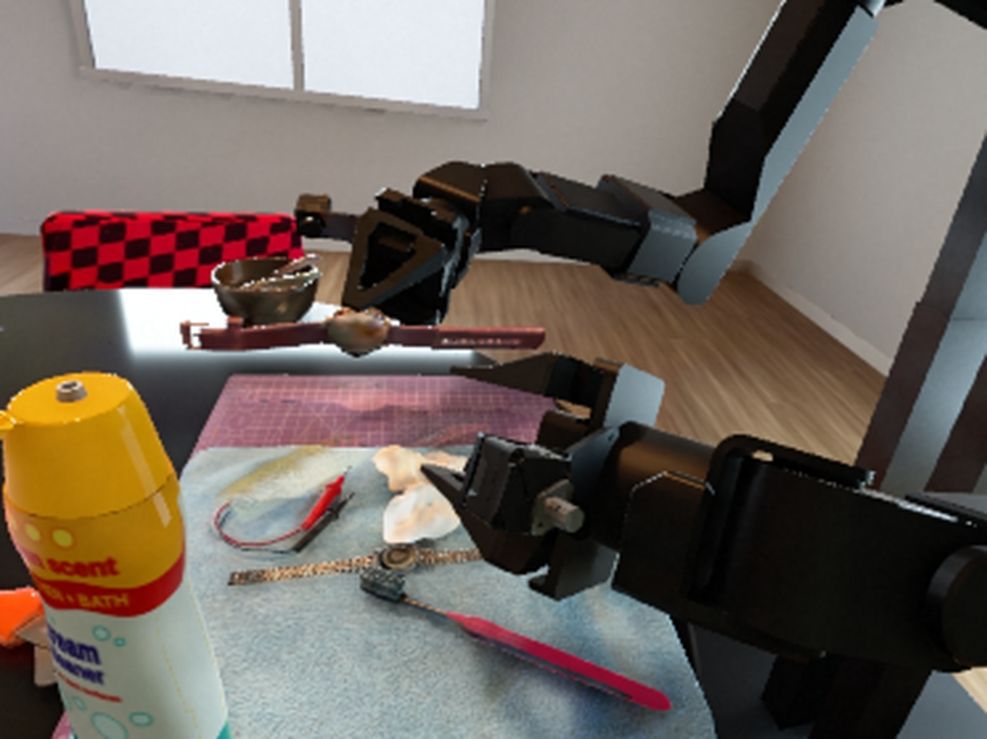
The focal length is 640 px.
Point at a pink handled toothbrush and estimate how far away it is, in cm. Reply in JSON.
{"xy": [379, 589], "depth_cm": 38.1}
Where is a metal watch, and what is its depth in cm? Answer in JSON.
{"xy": [379, 557], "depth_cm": 41.2}
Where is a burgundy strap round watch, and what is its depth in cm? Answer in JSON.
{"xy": [345, 337], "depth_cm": 43.4}
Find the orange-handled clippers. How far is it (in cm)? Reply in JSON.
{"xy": [11, 610], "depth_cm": 34.5}
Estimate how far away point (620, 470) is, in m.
0.263
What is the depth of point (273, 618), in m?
0.368
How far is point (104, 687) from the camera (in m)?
0.214
